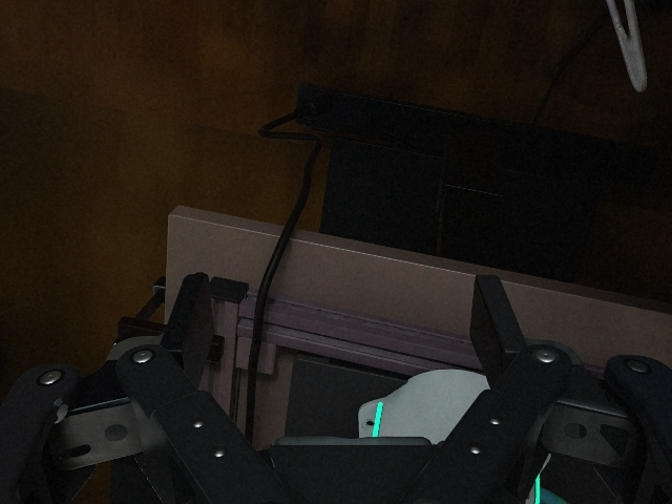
<question>I need to know: is the spot at column 418, row 498 over 5 cm from the camera? Answer in JSON.</question>
<answer>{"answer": true}</answer>
<question>I want to know how far the spot at column 64, row 232 is from the camera. Answer in cm. Answer in JSON.</question>
<answer>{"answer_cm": 157.6}</answer>
<question>Tell me the distance from the viewpoint to the spot at column 603, row 245. Answer in cm. Answer in JSON.</question>
<answer>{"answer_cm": 136.7}</answer>
<question>The spot at column 393, row 475 and the spot at column 128, row 34: how much farther off is the second one, in cm? Answer in JSON.</question>
<answer>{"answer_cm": 122.0}</answer>
<question>Which is further into the scene, the spot at column 537, row 384 or the spot at column 128, row 482? Answer in JSON.</question>
<answer>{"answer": "spot at column 128, row 482"}</answer>
